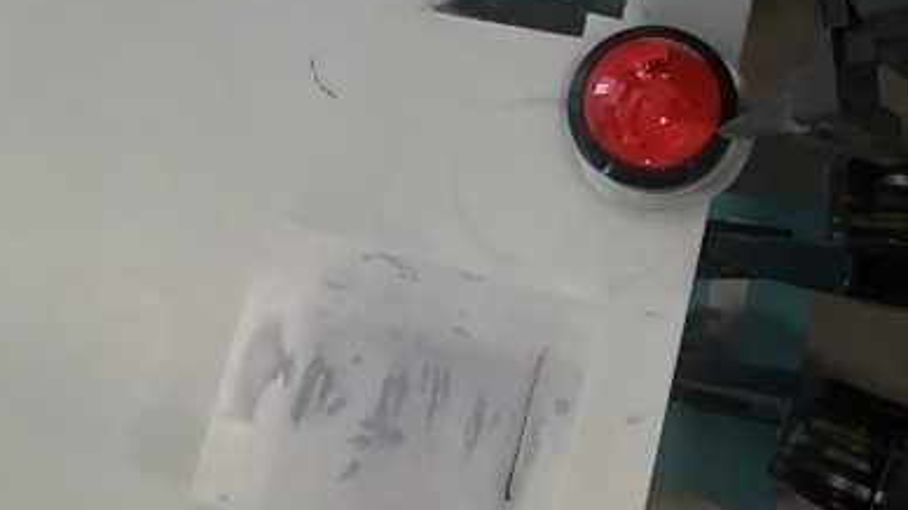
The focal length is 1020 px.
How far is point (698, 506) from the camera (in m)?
1.27
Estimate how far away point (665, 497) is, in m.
1.28
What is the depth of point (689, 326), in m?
1.29
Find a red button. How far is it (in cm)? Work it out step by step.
Pixel: (628, 111)
Edge pixels: (659, 26), (659, 212)
Size in pixels = 212 - 26 = 186 px
Real size: about 11.4 cm
Depth = focal length * real size / size in pixels = 1020 * 11.4 / 186 = 62.5 cm
